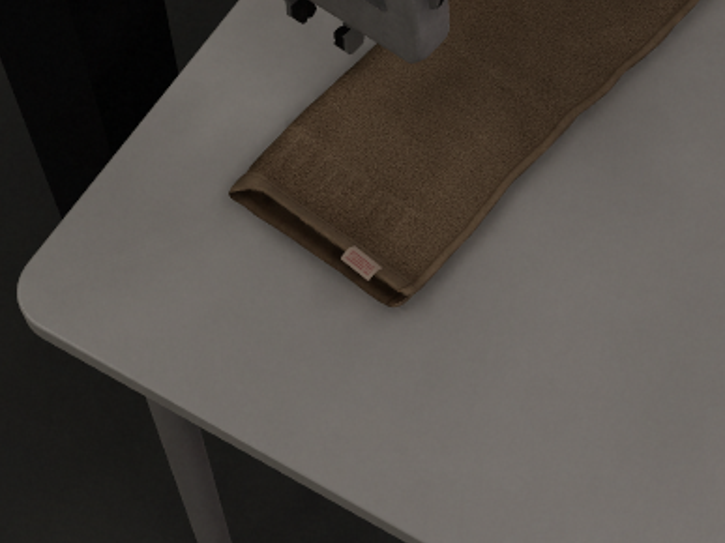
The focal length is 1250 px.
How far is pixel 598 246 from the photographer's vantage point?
0.92 meters

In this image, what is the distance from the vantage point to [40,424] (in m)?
1.72

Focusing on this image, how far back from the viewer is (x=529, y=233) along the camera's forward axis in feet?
3.04

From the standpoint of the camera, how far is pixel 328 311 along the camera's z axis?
0.89m

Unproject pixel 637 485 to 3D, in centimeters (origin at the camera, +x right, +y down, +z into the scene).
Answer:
(18.3, 14.2, 83.2)

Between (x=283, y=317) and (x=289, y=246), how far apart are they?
0.06 metres

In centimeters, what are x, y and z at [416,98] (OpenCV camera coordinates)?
(4.3, -13.6, 97.3)

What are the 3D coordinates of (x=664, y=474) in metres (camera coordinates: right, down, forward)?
(0.202, 0.135, 0.836)

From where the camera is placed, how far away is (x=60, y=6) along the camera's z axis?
1.27 metres

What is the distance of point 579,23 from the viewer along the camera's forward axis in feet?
3.32

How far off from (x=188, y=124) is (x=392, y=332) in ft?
0.78

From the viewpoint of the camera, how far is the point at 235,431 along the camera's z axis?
0.85 m

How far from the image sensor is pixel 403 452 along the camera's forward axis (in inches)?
33.16

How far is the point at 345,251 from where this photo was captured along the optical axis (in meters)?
0.89
